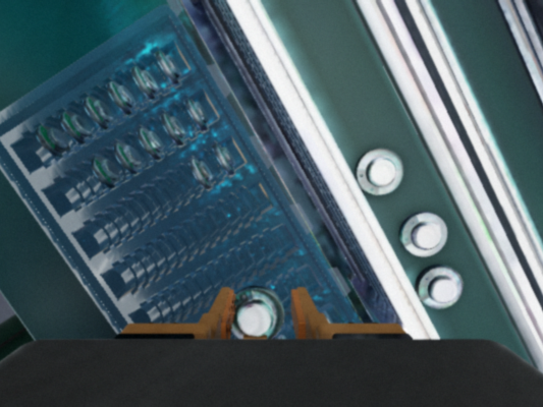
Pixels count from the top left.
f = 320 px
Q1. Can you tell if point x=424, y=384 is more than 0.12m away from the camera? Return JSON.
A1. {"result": false}

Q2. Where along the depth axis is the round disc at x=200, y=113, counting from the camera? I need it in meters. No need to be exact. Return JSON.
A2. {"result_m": 0.28}

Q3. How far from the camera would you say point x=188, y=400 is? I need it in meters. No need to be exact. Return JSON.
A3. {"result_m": 0.06}

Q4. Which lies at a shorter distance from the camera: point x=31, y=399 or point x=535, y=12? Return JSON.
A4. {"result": "point x=31, y=399"}

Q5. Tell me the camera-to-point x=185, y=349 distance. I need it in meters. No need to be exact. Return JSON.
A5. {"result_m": 0.08}

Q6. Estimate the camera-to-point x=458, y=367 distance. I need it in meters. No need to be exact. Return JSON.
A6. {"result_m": 0.08}

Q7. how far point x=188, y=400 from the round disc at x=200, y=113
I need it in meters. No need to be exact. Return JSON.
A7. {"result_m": 0.25}

